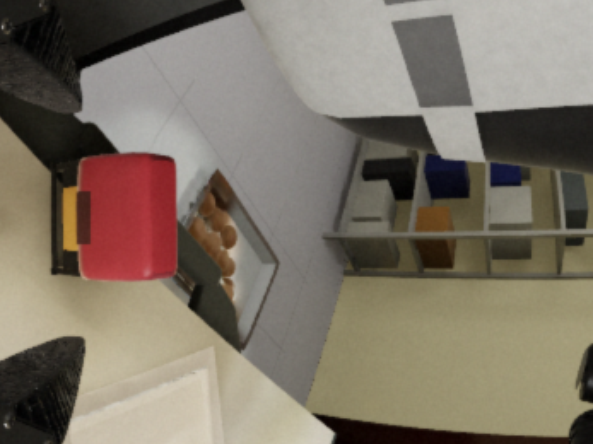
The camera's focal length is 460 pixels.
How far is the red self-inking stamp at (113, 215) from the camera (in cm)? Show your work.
Real span: about 6.8 cm
Edges: (113, 153), (115, 281)
Span in the image = sqrt((115 - 113)^2 + (281 - 153)^2) = 128 px
Depth = focal length * real span / span in the image = 460 * 6.8 / 128 = 24.4 cm
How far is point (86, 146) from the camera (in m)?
0.304
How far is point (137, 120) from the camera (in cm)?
148.5
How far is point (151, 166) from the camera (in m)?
0.227
